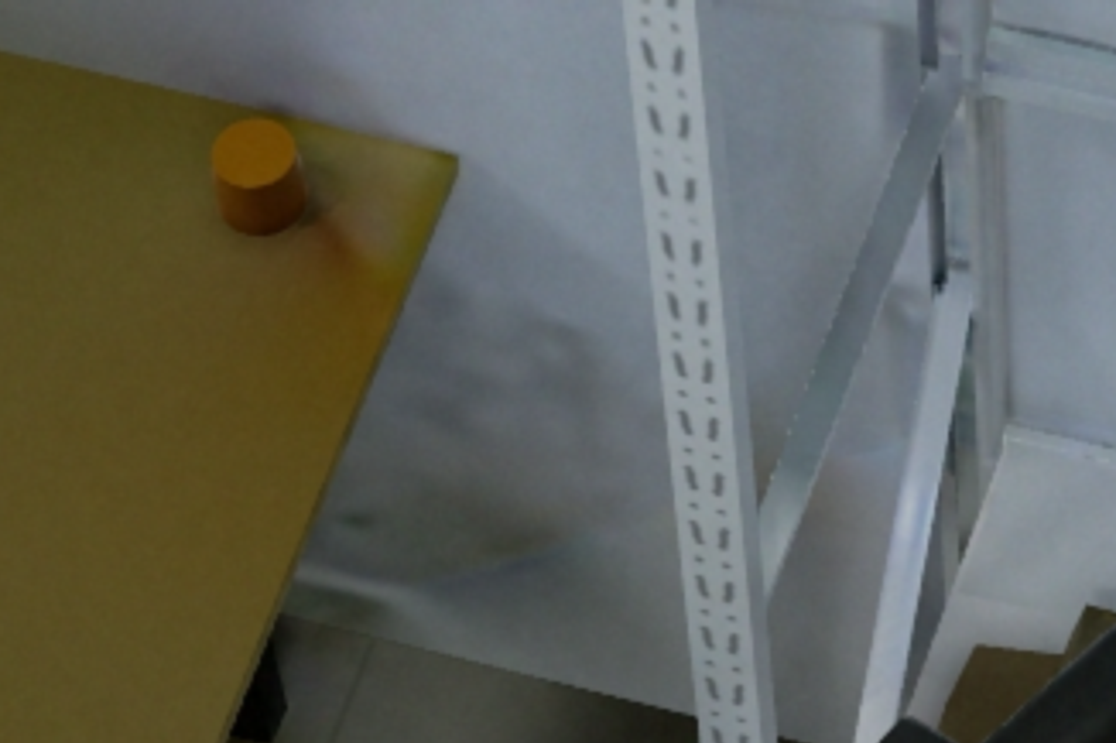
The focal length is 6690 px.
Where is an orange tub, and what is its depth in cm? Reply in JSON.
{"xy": [255, 148], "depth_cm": 465.8}
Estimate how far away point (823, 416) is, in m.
4.245
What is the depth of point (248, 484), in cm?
457.6
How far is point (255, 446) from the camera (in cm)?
459.2
